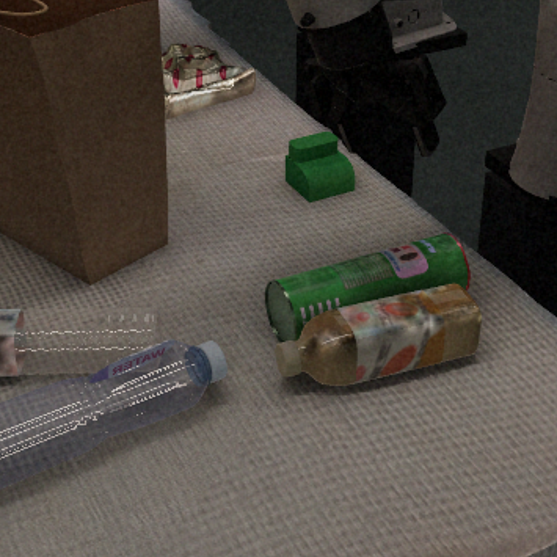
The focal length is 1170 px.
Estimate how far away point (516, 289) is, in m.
1.210
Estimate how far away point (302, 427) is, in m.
1.013
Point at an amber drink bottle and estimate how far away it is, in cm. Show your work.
Pixel: (367, 327)
Edges: (299, 356), (481, 315)
Size in the image = sqrt((481 - 299)^2 + (356 - 315)^2) = 187 px
Actual size ≈ 17.4 cm
Distance from the camera = focal length * actual size / size in the image = 1170 * 17.4 / 187 = 108.9 cm
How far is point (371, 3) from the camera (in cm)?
104.0
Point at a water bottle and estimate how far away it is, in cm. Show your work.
Pixel: (57, 436)
Edges: (68, 378), (95, 446)
Size in the image = sqrt((95 - 68)^2 + (446 - 378)^2) = 73 px
Actual size ≈ 6.1 cm
Distance from the camera = focal length * actual size / size in the image = 1170 * 6.1 / 73 = 97.8 cm
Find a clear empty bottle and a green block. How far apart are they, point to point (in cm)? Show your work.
Clear empty bottle: pixel (115, 336), depth ≈ 104.4 cm
Green block: pixel (319, 151), depth ≈ 136.9 cm
Offset in the image plane ≈ 24.5 cm
Depth offset = 136.9 - 104.4 = 32.5 cm
Straight-line distance = sqrt(offset in the image plane^2 + depth offset^2) = sqrt(24.5^2 + 32.5^2) = 40.7 cm
